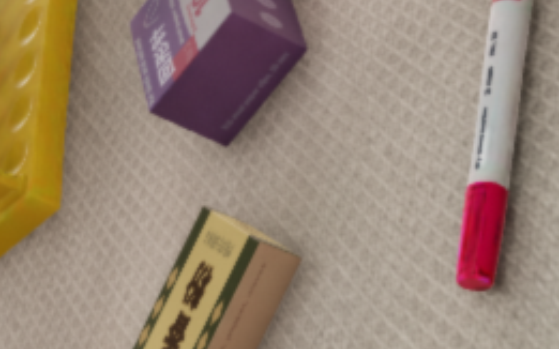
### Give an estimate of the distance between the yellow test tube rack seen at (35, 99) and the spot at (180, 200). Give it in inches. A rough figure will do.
7 inches or so.

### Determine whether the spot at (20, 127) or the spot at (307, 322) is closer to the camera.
Closer: the spot at (307, 322)

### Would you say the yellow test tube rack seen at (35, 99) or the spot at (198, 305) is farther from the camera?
The yellow test tube rack seen at (35, 99) is further away.

